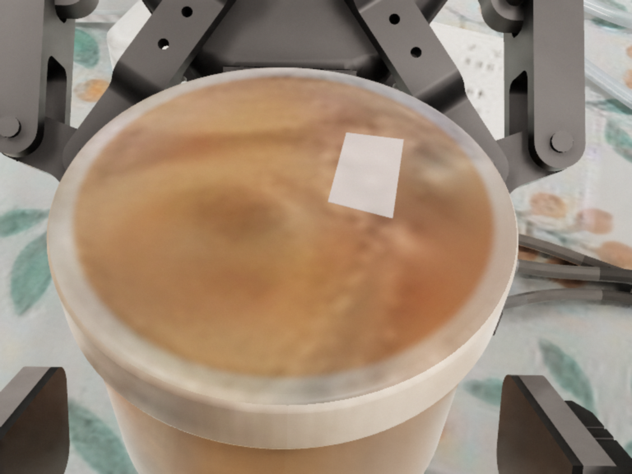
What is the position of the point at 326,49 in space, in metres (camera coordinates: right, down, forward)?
(0.002, -0.043, 0.172)

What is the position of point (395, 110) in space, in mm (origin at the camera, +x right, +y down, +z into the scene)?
(16, -26, 151)

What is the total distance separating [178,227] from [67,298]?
22 millimetres

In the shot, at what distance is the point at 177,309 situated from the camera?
11.5cm

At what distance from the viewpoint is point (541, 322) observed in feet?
1.040

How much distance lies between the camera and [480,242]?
5.00 inches

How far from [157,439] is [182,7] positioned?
9.4 cm

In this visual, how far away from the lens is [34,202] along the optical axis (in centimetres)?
35.0

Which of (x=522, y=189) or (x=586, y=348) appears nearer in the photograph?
(x=586, y=348)

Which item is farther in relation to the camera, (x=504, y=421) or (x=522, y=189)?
(x=522, y=189)

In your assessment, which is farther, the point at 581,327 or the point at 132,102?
the point at 581,327

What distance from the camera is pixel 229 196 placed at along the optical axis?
0.132m

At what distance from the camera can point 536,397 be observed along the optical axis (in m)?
0.133

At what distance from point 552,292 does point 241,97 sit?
21.0 centimetres

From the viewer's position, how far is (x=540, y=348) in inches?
12.14

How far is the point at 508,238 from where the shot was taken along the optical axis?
128 mm

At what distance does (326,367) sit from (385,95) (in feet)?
0.221
